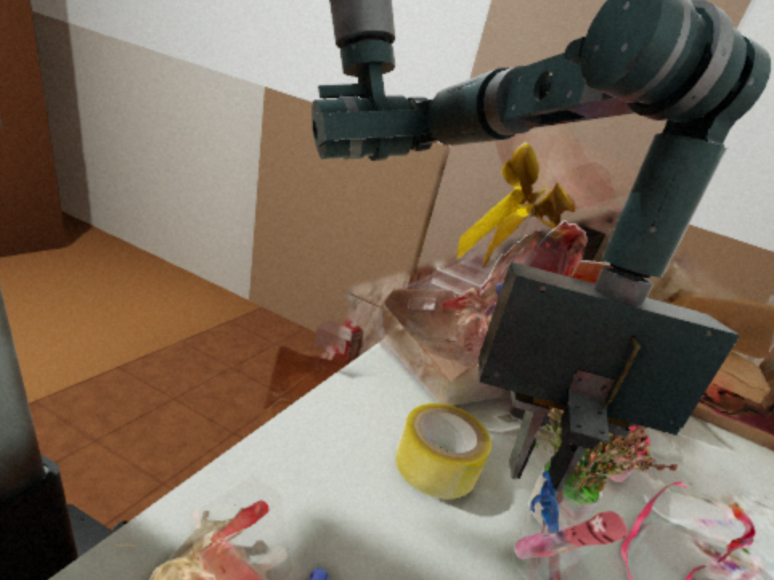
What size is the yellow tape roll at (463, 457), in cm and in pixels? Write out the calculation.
Actual size: about 12.7 cm
Opposite edges: (428, 494), (457, 408)
Size in pixels = sqrt((457 - 428)^2 + (494 - 408)^2) = 91 px
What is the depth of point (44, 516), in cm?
43.8
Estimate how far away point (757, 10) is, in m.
1.27
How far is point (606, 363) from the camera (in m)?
0.30
